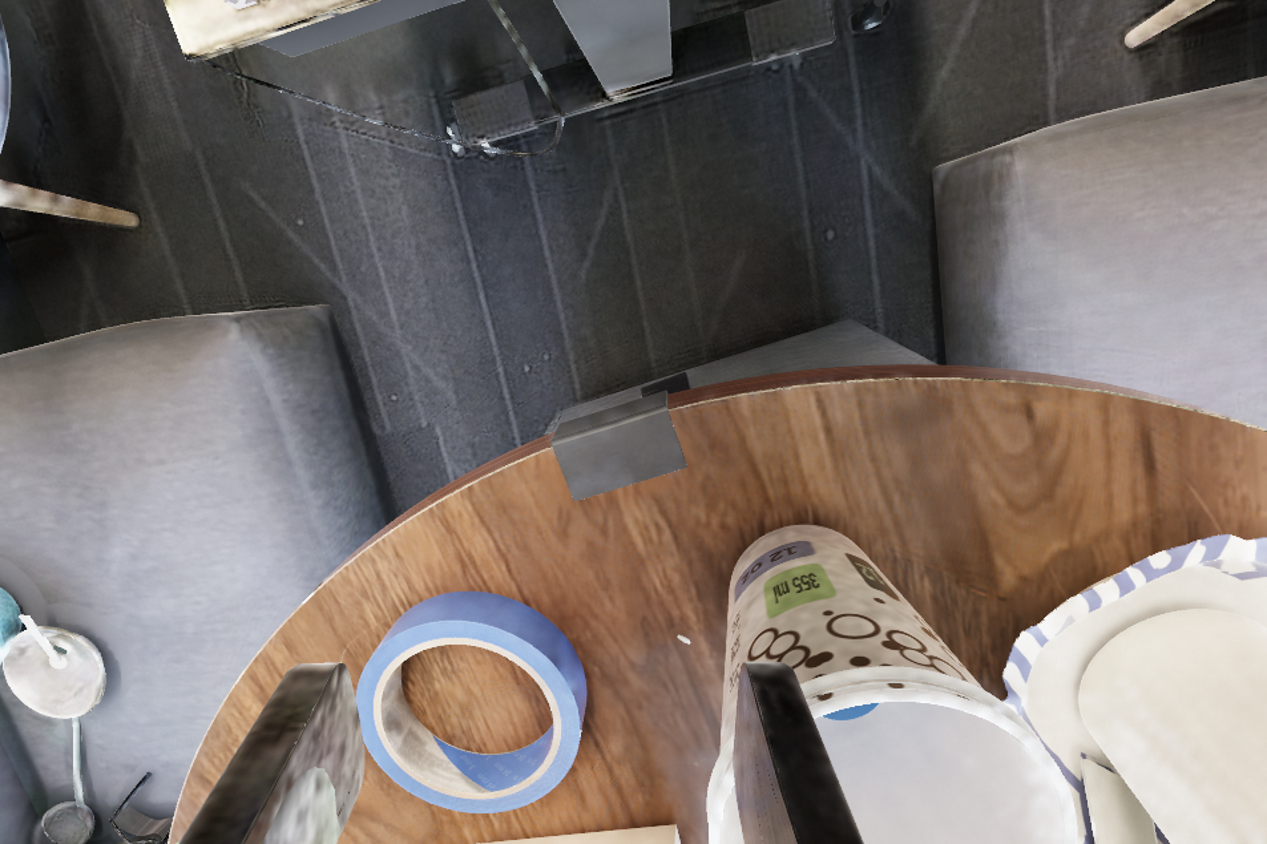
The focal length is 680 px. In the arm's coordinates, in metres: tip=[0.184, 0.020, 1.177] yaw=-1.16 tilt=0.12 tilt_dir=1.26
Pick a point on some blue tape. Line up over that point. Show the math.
Blue tape: pixel (418, 756)
Going straight down, the gripper lands at: (660, 259)
Error right in the image ≈ -0.092 m
Error up in the image ≈ -0.167 m
Image right, in the arm's axes = (cos(yaw), sin(yaw)) = (cos(-1.16), sin(-1.16)) = (0.399, -0.917)
Image up, in the arm's axes = (-sin(yaw), cos(yaw)) = (0.917, 0.399)
Move = error right × image right + error up × image up = -0.092 × (0.399, -0.917) + (-0.167) × (0.917, 0.399) = (-0.190, 0.018) m
Target = tip + move = (0.184, 0.020) + (-0.190, 0.018) = (-0.006, 0.038) m
Distance to move = √((-0.190)² + 0.018²) = 0.191 m
Lined up before moving (within 0.02 m)? 0.191 ≥ 0.02, so no
